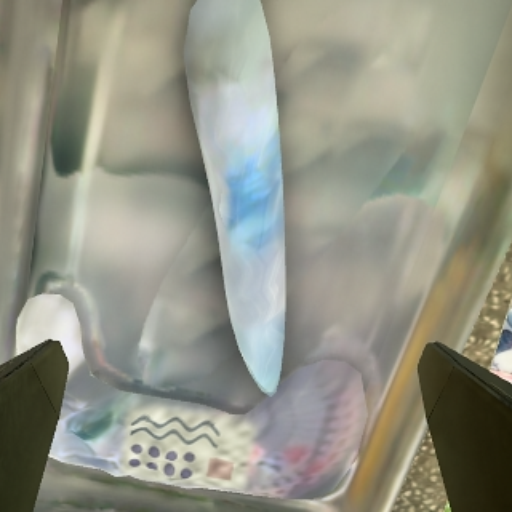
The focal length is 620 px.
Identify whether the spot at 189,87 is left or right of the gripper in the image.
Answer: Left.
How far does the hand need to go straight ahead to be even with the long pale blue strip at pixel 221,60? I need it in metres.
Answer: 0.11 metres.
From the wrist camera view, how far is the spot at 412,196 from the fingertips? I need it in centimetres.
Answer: 13 centimetres.
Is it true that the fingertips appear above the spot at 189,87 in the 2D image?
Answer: No.
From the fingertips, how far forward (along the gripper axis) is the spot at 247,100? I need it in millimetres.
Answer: 104 millimetres.
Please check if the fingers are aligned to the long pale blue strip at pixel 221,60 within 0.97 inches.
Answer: Yes.
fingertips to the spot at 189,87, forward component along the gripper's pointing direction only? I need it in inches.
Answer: 4 inches.
